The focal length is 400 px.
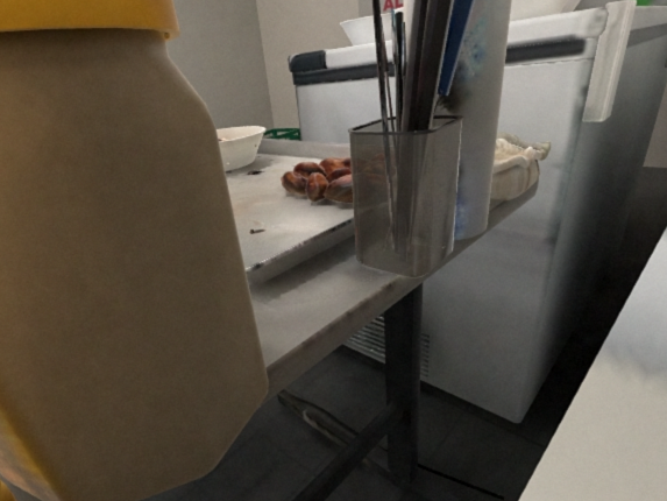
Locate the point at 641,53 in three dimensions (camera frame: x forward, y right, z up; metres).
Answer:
(0.955, 0.652, 0.410)

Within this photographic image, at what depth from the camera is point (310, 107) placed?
100.8 cm

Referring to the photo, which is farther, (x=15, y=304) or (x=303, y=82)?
(x=303, y=82)

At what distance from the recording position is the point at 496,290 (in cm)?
86.5

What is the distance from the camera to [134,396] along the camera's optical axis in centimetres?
13.0

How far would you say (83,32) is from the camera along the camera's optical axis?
10.9cm

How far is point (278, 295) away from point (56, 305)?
7.45 inches

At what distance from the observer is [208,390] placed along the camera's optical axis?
152 mm

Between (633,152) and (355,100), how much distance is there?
90.3cm

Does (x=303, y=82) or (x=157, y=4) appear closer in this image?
(x=157, y=4)

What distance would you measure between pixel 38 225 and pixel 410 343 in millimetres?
632

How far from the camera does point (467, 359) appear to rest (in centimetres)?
97.6

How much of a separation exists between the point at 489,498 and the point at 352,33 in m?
1.074

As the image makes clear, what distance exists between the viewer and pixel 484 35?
0.299m

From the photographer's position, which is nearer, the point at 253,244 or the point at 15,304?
the point at 15,304

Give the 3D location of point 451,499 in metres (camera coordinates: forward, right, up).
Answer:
(0.789, 0.232, -0.513)

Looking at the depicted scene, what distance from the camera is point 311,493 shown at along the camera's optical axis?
58.4 centimetres
